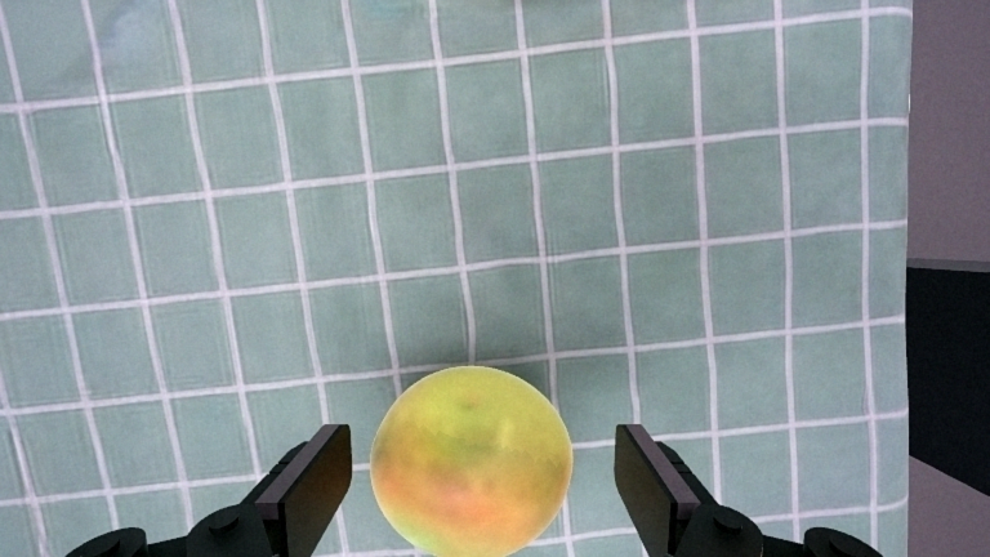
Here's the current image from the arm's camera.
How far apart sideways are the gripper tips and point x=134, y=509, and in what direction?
Looks like 17.9 cm left.

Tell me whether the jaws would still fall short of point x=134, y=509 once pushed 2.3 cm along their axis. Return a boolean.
true

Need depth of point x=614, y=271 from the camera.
17.7 cm, roughly.

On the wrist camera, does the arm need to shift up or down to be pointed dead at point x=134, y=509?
Go down to aim at point x=134, y=509.

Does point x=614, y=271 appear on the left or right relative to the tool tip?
I'm going with right.

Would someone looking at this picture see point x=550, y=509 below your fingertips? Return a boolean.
True.

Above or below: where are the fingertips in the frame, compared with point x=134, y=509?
The fingertips appear above point x=134, y=509 in the frame.

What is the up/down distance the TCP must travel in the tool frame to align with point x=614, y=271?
Should be 5.1 cm up.

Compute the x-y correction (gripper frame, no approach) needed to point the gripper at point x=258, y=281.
Move 10.9 cm left and 4.6 cm up.

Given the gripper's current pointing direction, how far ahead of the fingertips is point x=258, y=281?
That'd be 5.8 cm.

